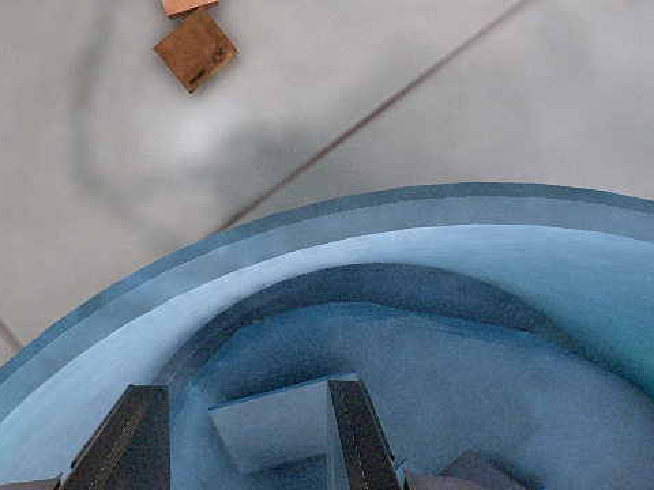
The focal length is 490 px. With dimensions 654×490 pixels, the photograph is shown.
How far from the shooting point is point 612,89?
0.766 ft

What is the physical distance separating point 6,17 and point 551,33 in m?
0.24

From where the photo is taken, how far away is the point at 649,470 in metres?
0.22

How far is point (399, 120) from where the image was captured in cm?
22.6

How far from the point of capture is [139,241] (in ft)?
0.73

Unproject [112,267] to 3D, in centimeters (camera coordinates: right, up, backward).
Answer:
(-10.1, -1.1, -22.2)

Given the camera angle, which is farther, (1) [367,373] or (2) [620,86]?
(2) [620,86]

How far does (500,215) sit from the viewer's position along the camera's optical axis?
109mm

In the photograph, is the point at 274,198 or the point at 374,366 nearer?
the point at 374,366

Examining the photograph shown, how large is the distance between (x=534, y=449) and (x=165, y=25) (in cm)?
24.0

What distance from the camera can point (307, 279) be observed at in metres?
0.23

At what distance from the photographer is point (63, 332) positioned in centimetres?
10.4

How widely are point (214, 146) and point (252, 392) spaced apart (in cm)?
11.0

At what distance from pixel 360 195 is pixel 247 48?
140 millimetres

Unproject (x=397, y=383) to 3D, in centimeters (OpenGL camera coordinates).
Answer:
(2.8, -5.6, -20.2)

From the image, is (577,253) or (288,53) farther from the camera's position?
(288,53)

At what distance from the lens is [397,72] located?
0.22m

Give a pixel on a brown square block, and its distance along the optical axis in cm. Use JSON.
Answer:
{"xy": [200, 59], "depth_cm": 20.9}
